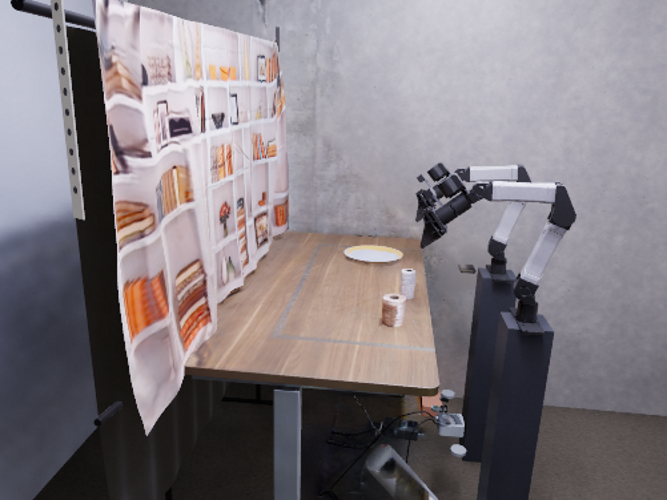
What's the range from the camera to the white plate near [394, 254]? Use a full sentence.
By my estimate, the white plate near [394, 254] is 2.40 m from the camera.
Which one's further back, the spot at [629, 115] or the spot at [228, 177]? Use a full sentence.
In this photo, of the spot at [629, 115] and the spot at [228, 177], the more distant one is the spot at [629, 115].
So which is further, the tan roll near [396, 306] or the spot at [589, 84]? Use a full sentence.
Between the tan roll near [396, 306] and the spot at [589, 84], the greater distance from the camera belongs to the spot at [589, 84].
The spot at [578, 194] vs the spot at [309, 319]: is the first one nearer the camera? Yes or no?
no
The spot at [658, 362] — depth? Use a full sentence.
The scene depth at the spot at [658, 362] is 2.69 m.
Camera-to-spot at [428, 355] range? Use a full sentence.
The distance between the lens and the spot at [428, 355] is 1.46 m.
